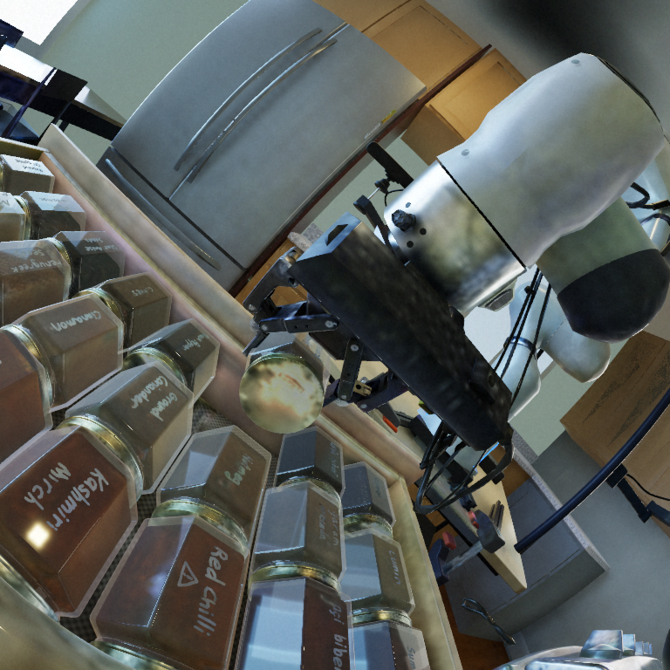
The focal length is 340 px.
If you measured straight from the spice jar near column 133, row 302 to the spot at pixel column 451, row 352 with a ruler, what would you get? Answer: 264 mm
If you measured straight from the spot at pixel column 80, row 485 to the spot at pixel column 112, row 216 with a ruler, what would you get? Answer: 329 mm
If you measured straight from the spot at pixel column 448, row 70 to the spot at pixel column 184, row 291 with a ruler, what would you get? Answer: 1722 mm
